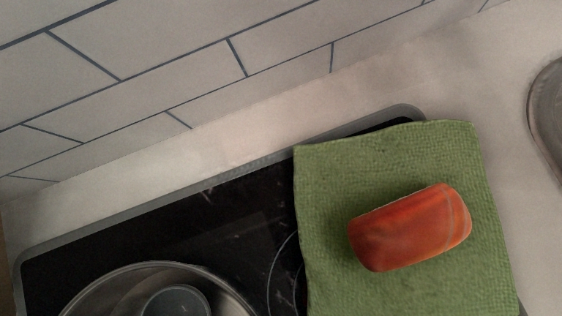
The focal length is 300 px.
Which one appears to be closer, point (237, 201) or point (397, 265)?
point (397, 265)

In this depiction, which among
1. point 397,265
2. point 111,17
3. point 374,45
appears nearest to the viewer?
point 111,17

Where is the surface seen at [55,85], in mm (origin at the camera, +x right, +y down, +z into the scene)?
(-89, -29, 118)

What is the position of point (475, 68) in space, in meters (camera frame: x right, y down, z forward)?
(0.121, -0.056, 0.185)

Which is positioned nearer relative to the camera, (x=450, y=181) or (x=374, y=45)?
(x=450, y=181)

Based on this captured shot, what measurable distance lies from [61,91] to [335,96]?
14.4 cm

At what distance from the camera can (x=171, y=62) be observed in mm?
130

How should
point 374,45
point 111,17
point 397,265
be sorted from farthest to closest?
point 374,45, point 397,265, point 111,17

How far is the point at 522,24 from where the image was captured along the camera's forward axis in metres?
0.19

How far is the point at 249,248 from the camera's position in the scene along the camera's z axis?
0.18 metres

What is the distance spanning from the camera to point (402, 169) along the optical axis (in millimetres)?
165

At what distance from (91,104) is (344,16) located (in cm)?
12.6

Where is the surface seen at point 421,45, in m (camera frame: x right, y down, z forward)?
(0.091, -0.073, 0.192)

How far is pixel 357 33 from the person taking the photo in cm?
16.2

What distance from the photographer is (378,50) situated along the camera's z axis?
0.629 feet

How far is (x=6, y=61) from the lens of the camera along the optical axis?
3.90 inches

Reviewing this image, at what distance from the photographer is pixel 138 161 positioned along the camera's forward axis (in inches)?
7.91

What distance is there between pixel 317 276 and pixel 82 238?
151 millimetres

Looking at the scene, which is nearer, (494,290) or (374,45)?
(494,290)

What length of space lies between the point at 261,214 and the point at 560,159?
171 millimetres

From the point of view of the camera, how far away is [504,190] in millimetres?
170

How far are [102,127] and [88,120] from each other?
12 millimetres

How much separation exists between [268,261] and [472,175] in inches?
4.84
